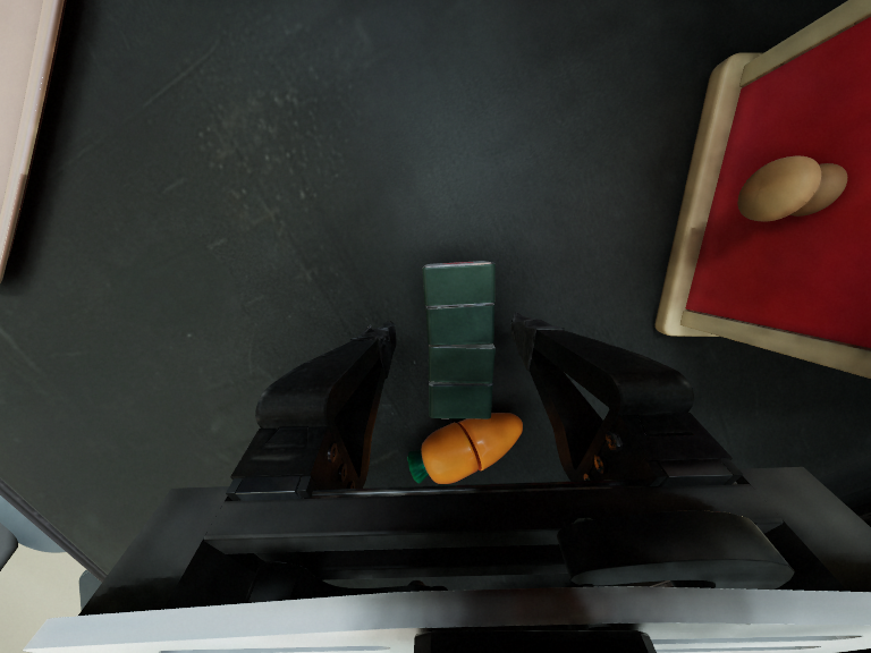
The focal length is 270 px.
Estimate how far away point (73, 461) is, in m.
0.214
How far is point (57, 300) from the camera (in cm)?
18.1
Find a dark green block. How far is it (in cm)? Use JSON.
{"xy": [457, 332], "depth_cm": 14.4}
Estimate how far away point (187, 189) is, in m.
0.163
